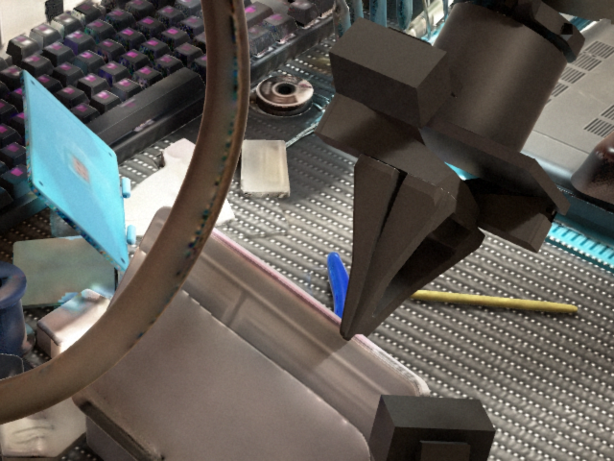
Depth-wise, the spot at pixel column 487, row 181 or the small wire spool seen at column 272, row 96: which comes first?
Answer:
The spot at pixel column 487, row 181.
Looking at this photo, would you say the spot at pixel column 94, row 83 is nearer to the camera than the spot at pixel column 415, row 414? Answer yes or no.
Answer:
No.
How far into the scene is the small block seen at column 271, row 159, counting from the camera, in cm?
Answer:
109.1 cm.
Find the distance between the small block seen at column 271, row 159 and the small wire spool seen at column 272, row 96. (in cm)
Answer:
6.8 cm.
Which of the blue rectangular plate seen at column 63, row 157 and the spot at pixel column 532, row 32 is at the front, depth-wise?
Answer:
The spot at pixel column 532, row 32.
Let me know the depth of the spot at pixel column 496, row 4. (in cm)
Answer:
76.2 cm.
